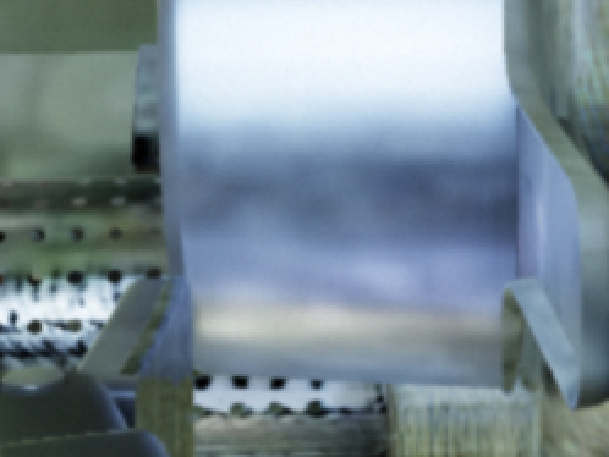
the silver measuring cup near column 375, row 142 depth value ... 24 cm
distance the silver measuring cup near column 375, row 142 to the point at column 527, row 142 ... 2 cm
the point at column 600, row 204 camera distance ... 17 cm
